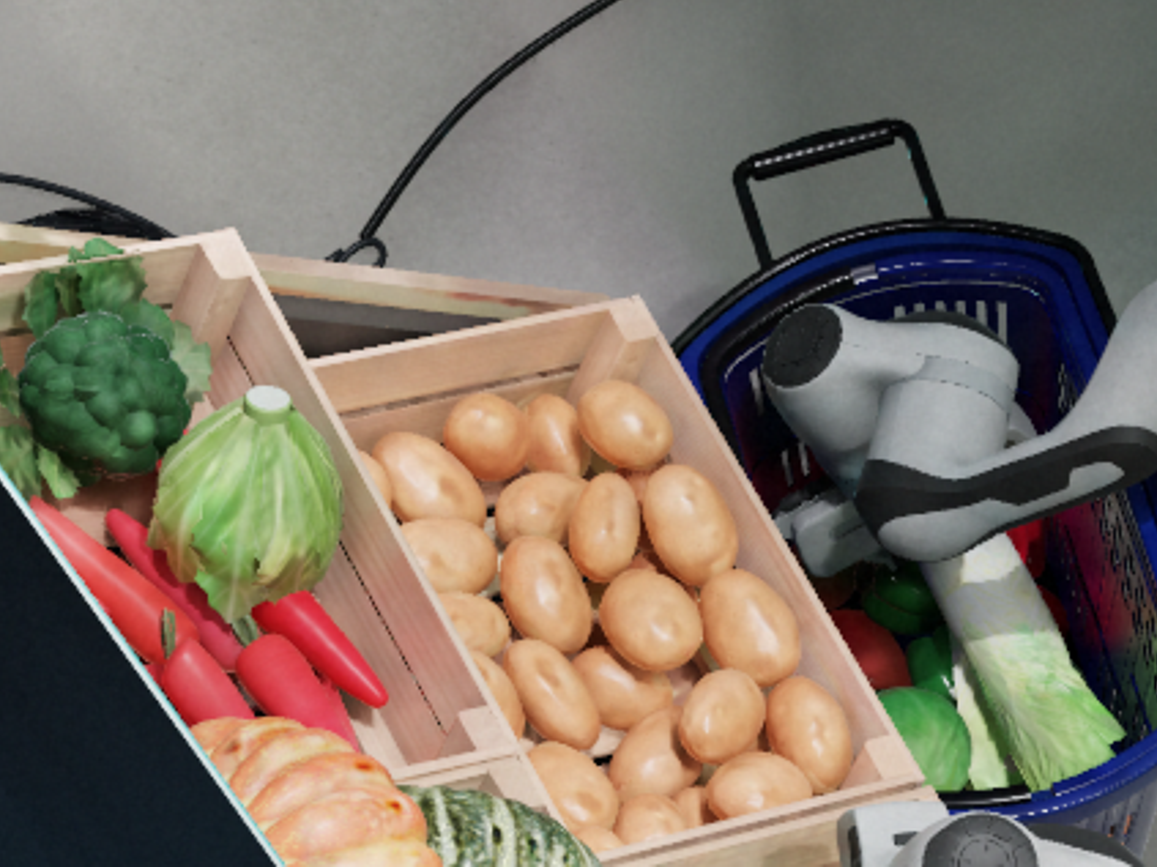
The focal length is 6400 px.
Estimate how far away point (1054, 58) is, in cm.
523.0
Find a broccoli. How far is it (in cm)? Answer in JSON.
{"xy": [132, 406], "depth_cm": 412.8}
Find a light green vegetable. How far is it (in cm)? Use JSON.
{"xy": [233, 471], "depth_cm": 409.3}
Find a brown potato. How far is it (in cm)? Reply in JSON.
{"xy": [611, 548], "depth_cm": 447.8}
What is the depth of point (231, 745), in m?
3.765
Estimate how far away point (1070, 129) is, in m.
5.198
